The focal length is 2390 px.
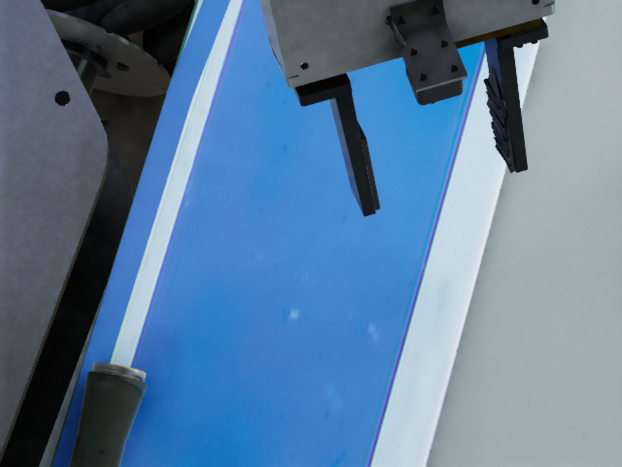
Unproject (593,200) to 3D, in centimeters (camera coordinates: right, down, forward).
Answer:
(16.0, -1.8, 135.9)

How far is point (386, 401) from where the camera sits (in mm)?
1329

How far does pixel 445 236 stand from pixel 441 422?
0.348ft

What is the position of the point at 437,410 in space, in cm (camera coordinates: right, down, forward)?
(7.0, 9.8, 132.6)

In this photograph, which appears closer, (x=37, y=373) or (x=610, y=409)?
(x=610, y=409)

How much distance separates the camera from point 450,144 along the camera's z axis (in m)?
1.37

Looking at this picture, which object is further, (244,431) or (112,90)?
(112,90)

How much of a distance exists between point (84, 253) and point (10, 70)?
0.632ft

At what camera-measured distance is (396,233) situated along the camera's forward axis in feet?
4.45

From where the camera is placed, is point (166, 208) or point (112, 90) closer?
point (166, 208)

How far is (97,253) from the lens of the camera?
6.550 ft

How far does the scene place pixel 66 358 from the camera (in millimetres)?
1972

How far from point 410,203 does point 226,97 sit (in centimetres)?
12.5

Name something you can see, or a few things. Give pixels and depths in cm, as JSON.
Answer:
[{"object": "narrow blue strip", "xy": [152, 189], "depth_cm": 137.2}]

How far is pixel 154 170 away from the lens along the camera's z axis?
54.16 inches

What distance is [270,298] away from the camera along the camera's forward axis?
53.15 inches

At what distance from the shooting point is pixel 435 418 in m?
1.32

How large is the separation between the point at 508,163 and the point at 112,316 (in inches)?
9.75
